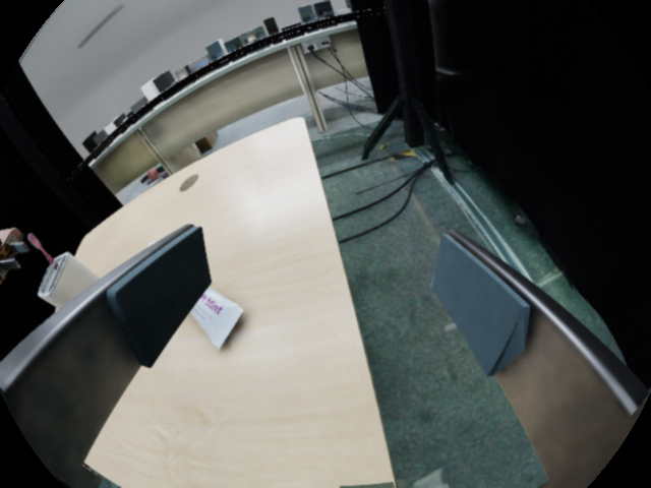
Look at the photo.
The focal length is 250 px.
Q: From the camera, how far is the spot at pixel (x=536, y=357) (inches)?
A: 1.2
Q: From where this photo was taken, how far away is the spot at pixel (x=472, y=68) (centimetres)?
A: 86.3
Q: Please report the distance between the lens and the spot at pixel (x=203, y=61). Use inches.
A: 43.1
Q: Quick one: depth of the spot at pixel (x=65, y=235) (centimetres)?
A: 98.7
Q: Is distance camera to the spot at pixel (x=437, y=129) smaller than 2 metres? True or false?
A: True.
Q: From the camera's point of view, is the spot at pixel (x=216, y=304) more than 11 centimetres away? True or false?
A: True.
